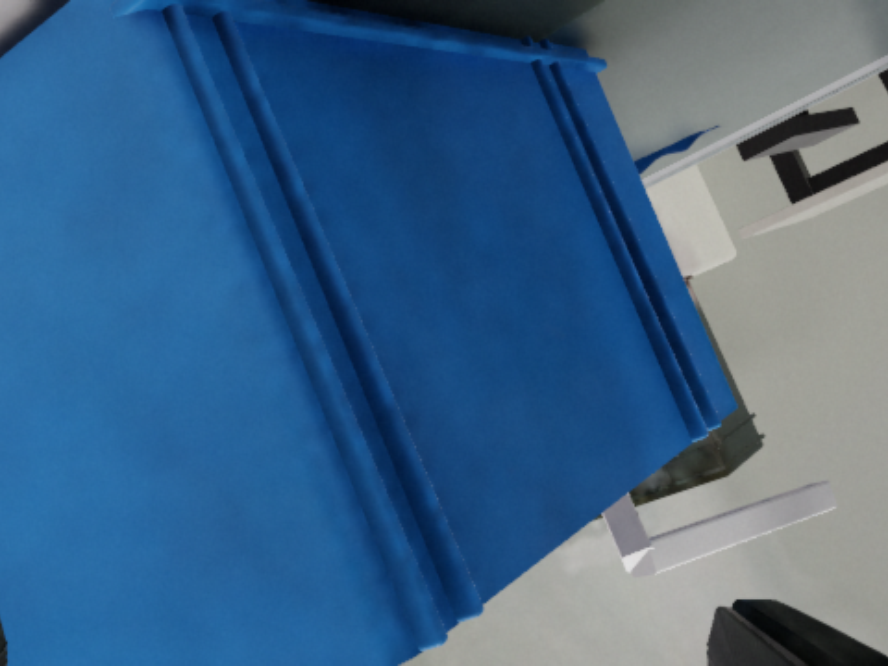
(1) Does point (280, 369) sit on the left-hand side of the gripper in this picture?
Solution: yes
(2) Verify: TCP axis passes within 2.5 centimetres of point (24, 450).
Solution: no
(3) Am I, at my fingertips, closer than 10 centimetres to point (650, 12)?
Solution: no
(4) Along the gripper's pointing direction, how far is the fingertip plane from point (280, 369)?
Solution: 3.8 centimetres
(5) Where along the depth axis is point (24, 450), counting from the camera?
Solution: 19.7 centimetres
